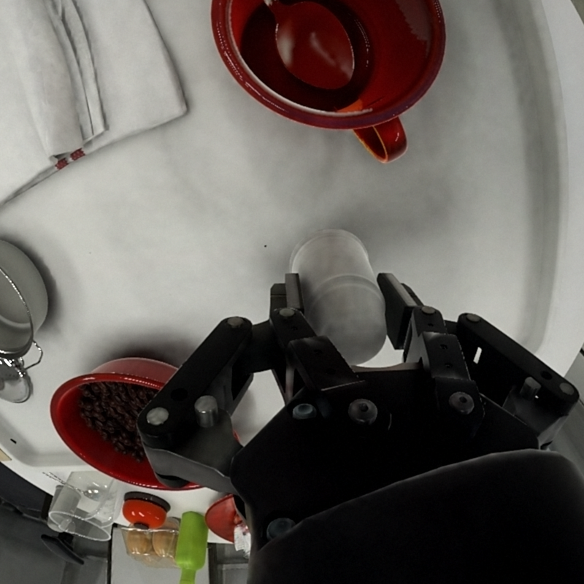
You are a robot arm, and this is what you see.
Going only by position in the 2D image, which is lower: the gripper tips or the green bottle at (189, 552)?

the green bottle at (189, 552)

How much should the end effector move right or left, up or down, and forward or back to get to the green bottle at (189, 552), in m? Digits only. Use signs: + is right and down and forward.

[-0.130, +0.408, +0.013]

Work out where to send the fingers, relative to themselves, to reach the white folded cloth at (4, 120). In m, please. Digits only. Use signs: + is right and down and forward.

[-0.205, -0.101, +0.035]

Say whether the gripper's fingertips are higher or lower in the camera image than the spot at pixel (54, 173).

lower

